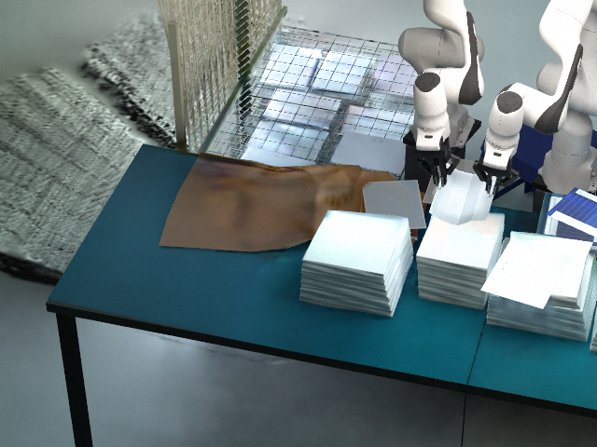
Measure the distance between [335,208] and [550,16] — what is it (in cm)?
86.7

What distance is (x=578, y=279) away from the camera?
13.991 feet

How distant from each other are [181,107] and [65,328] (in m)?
0.836

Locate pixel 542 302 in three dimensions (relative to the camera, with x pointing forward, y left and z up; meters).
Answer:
(4.197, -0.639, -0.207)

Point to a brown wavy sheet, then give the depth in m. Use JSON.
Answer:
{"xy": [221, 209], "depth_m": 4.732}

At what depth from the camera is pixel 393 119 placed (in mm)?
5396

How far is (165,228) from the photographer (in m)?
4.665

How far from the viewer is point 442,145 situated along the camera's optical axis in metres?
4.323

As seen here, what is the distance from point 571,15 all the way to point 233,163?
1.186 metres

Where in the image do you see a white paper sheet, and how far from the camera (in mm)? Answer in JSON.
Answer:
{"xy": [525, 271], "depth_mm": 4292}

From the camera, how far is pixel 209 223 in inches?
184.31

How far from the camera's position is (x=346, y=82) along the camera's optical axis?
5570 millimetres

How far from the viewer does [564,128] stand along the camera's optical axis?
462.5cm

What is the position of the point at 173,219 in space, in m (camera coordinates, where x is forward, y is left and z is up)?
(4.698, 0.365, 0.012)

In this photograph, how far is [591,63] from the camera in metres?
4.492

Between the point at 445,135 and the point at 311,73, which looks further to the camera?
the point at 311,73

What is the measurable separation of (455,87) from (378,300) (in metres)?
0.613

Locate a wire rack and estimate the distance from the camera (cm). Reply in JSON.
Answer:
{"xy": [178, 84], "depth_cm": 488.0}

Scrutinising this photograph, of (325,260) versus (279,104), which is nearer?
(325,260)

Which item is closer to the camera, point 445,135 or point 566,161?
point 445,135
